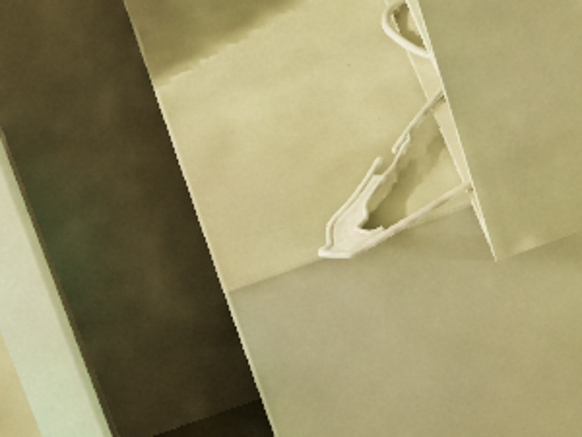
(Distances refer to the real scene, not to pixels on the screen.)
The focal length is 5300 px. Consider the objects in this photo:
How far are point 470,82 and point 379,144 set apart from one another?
270mm

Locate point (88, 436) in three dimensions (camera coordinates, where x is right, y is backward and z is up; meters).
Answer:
(-0.177, -4.617, -0.189)

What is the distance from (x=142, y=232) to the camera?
5.18 m

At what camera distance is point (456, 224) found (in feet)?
13.97

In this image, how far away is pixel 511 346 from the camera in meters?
4.35

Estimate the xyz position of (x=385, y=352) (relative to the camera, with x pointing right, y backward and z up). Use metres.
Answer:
(0.077, -4.324, -0.109)

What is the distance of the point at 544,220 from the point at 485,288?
0.15 m

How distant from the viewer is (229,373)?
17.436 feet

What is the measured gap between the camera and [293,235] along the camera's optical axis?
168.16 inches

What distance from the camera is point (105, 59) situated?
5.04 meters

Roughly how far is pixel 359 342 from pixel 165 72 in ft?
1.03

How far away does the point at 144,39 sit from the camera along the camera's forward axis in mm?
4503

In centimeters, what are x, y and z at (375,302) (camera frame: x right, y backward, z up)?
(6.8, -428.8, -6.8)

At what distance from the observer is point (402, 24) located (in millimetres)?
4408

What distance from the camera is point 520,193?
13.618 feet

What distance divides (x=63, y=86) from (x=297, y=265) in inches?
33.22
